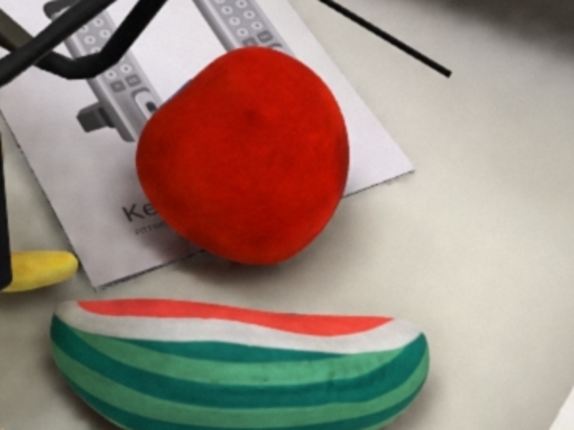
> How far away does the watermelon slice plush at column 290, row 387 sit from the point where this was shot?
0.467 meters.
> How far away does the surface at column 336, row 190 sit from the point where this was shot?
0.519 meters.
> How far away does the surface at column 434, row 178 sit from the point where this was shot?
0.588 meters.
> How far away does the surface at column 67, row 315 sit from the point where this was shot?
0.497 meters.
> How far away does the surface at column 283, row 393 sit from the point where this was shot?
0.468 meters.
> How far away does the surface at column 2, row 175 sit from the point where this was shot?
0.416 meters.
